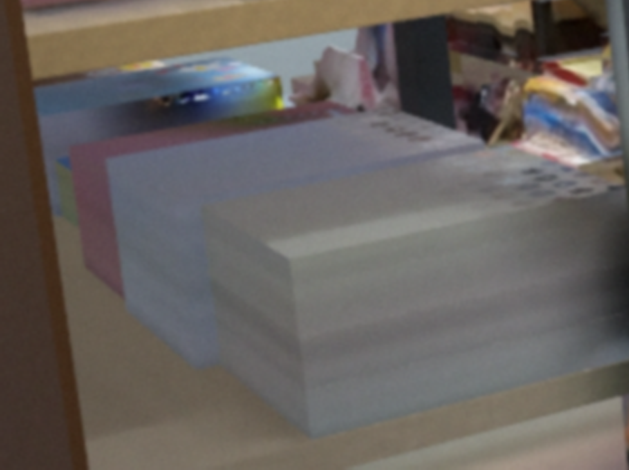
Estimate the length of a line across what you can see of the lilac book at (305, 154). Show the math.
Real size ≈ 21.5 cm
Opposite edges: (134, 186), (449, 129)
Size in the image = √((449 - 134)² + (186 - 129)²) = 320 px
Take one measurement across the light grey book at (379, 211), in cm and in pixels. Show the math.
Real size ≈ 21.4 cm
Opposite edges: (239, 240), (581, 171)
Size in the image = √((581 - 239)² + (240 - 171)²) = 349 px
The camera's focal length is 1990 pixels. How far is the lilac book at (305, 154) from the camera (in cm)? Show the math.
Depth = focal length · real size / size in the image = 1990 · 21.5 / 320 = 133.7 cm
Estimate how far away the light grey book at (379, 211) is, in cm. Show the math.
Depth = focal length · real size / size in the image = 1990 · 21.4 / 349 = 122.0 cm
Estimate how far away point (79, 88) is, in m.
1.79
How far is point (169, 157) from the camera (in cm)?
134.5
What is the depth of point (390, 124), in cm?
139.0
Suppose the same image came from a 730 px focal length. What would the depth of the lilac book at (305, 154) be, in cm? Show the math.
Depth = focal length · real size / size in the image = 730 · 21.5 / 320 = 49.0 cm
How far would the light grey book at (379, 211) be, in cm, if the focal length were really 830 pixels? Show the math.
Depth = focal length · real size / size in the image = 830 · 21.4 / 349 = 50.9 cm
